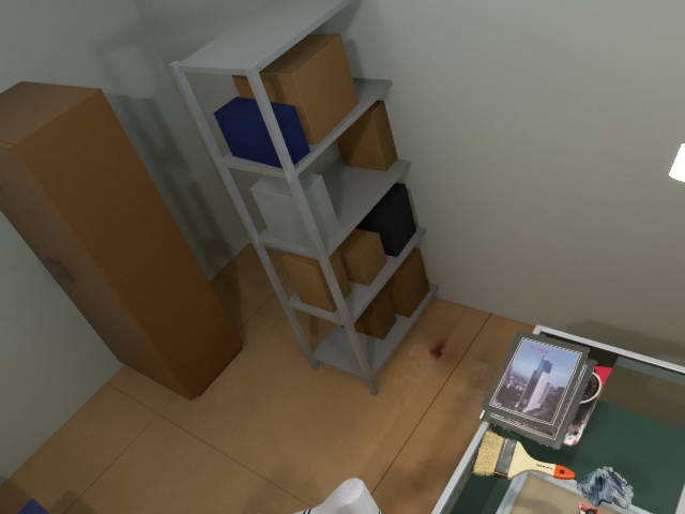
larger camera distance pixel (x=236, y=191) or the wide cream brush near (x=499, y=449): Pixel (x=236, y=191)
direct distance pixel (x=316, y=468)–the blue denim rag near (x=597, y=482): 1.7 metres
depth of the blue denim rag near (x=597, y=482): 1.4 metres
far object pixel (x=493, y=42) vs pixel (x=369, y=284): Pixel (x=369, y=284)
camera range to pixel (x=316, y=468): 2.9 metres
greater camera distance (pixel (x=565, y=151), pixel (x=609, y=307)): Pixel (x=609, y=307)
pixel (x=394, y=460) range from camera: 2.8 metres
